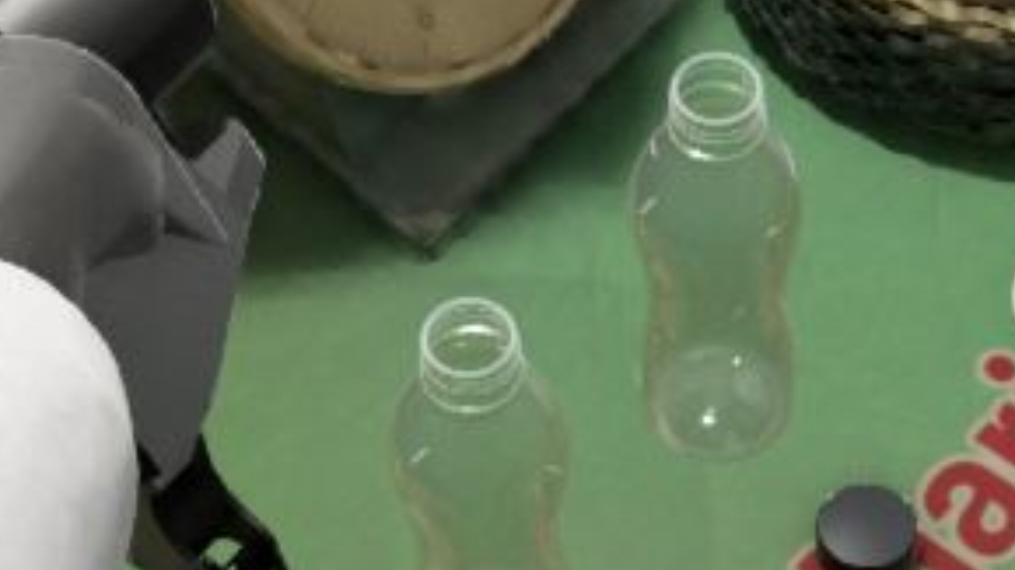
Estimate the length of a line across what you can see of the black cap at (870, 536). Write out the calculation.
Actual size: about 4.0 cm
Opposite edges: (815, 536), (917, 536)
Apparent size = 917 - 815 = 102 px
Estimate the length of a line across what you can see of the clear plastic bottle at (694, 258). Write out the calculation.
Actual size: about 5.8 cm
Opposite edges: (637, 258), (793, 258)
Apparent size = 793 - 637 = 156 px
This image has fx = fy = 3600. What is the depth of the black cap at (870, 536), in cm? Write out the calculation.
Distance = focal length * actual size / apparent size = 3600 * 4.0 / 102 = 141.2 cm
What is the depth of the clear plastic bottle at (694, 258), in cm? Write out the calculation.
Distance = focal length * actual size / apparent size = 3600 * 5.8 / 156 = 133.8 cm
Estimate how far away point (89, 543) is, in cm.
70.4
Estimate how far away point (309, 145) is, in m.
1.533
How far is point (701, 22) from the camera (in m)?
1.589
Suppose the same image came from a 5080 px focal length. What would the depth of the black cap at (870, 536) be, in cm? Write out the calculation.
Distance = focal length * actual size / apparent size = 5080 * 4.0 / 102 = 199.2 cm
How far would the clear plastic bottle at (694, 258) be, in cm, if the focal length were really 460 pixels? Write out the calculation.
Distance = focal length * actual size / apparent size = 460 * 5.8 / 156 = 17.1 cm
